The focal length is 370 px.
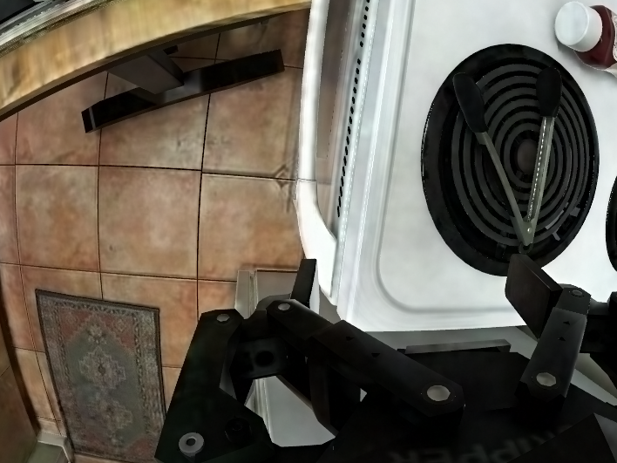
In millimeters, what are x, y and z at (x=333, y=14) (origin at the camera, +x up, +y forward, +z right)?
(409, 625, 36)

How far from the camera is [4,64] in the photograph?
1.217 feet

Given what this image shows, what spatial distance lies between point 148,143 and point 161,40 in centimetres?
72.9

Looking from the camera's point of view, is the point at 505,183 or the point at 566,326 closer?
the point at 566,326

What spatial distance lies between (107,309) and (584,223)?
134.3cm

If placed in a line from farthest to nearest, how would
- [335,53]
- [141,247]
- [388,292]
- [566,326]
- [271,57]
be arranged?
[141,247] → [271,57] → [335,53] → [388,292] → [566,326]

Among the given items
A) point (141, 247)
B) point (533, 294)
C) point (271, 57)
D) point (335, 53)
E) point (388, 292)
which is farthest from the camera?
point (141, 247)

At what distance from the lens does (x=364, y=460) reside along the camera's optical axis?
0.06 m

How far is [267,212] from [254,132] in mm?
255

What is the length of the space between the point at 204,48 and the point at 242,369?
3.778 feet

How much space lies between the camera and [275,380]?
613mm

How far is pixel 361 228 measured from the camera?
12.43 inches

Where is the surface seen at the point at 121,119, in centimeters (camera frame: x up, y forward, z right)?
(33.3, 99.5, -56.4)

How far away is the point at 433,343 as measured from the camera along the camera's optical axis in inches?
30.91

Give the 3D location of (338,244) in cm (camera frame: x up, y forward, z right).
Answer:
(-1.3, 38.0, 3.1)

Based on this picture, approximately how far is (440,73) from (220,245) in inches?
38.99

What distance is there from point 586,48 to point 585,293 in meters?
0.33

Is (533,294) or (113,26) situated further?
(113,26)

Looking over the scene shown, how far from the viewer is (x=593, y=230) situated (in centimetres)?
36.6

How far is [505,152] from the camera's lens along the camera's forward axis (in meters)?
0.31

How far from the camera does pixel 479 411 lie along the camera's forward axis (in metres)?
0.07

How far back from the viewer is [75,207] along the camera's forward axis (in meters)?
1.08
